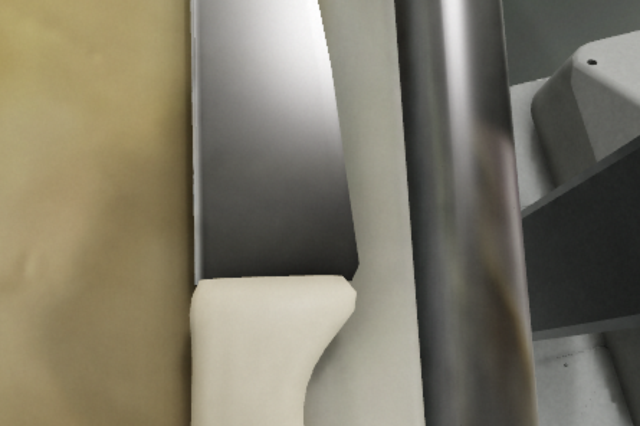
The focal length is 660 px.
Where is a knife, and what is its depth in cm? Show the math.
Pixel: (258, 36)
Edge pixels: (195, 283), (346, 281)
Apparent size = √((346 − 195)² + (283 − 281)²) = 151 px
Physical size ≈ 3.5 cm
Depth = focal length × physical size / apparent size = 660 × 3.5 / 151 = 15.3 cm
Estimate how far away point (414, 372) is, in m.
0.163
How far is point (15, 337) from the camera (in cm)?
16.4
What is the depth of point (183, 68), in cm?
17.4
